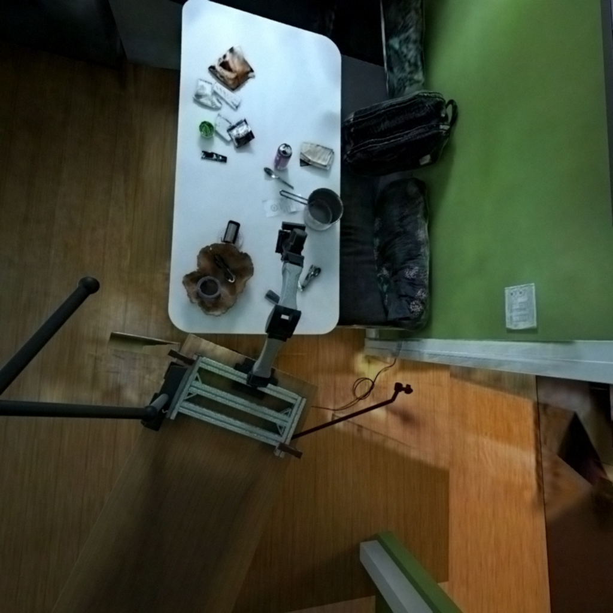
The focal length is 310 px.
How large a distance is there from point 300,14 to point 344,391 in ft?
7.857

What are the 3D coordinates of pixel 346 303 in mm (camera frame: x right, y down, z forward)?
(223, -18, 1711)

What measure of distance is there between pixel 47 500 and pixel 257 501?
1308mm

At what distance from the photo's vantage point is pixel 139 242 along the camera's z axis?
6.305 ft

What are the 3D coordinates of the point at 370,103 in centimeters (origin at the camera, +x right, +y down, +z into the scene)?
(39.6, -124.6, 187.6)

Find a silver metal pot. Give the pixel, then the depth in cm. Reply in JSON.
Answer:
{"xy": [327, 211], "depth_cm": 149.1}

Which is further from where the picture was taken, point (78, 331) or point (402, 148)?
point (78, 331)

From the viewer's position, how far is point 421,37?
1.693 metres

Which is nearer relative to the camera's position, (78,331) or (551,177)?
(551,177)

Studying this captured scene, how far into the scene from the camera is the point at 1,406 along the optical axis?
0.627 m

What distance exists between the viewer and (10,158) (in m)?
1.769

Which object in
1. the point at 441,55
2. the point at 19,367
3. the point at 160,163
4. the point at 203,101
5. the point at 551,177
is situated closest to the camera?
the point at 19,367

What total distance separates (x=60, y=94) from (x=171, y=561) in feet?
8.463

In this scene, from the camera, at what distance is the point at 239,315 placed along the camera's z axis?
1333 millimetres

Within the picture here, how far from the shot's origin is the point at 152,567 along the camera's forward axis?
3.765ft

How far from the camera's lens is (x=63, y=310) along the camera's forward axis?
734 millimetres

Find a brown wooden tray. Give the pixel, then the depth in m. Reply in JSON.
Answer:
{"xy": [230, 296], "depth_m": 1.296}

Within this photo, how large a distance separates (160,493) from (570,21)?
2298mm

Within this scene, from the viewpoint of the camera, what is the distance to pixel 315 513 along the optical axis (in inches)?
81.81

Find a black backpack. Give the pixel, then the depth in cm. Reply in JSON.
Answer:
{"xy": [366, 146], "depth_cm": 158.0}

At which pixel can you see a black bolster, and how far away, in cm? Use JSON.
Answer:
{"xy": [407, 306], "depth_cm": 158.0}
